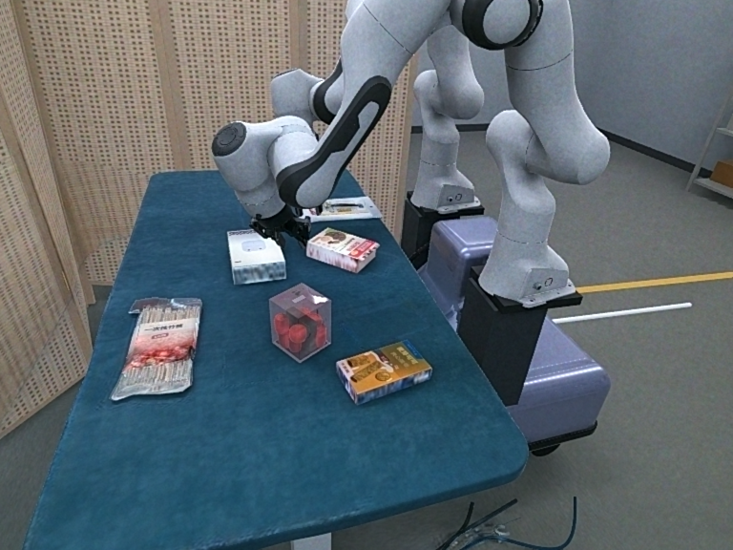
1. How far does pixel (200,226) lie from the point of view of this shot, in metres?
Approx. 1.32 m.
2. Measure how far the razor blister pack at (347,205) and the clear box at (309,325) are from each other. I need it in metres.
Approx. 0.68 m.
3. What depth does the camera see the clear box at (309,325) at, in metres?
Approx. 0.85 m.
4. How far does the camera sit from the razor blister pack at (347,205), in metres?
Approx. 1.46 m.
5. What's the z-distance of pixel (511,391) from the camera, in metres?
Approx. 1.22 m.
6. Please tell me the depth of pixel (570,373) as seen from the camera. I need it in metres.
Approx. 1.37 m.
7. Pixel (121,222) and pixel (465,195): which is further from the camera?
Pixel (121,222).
8. Estimate the distance from the camera to pixel (387,344). I need it in metres.
Approx. 0.93 m.
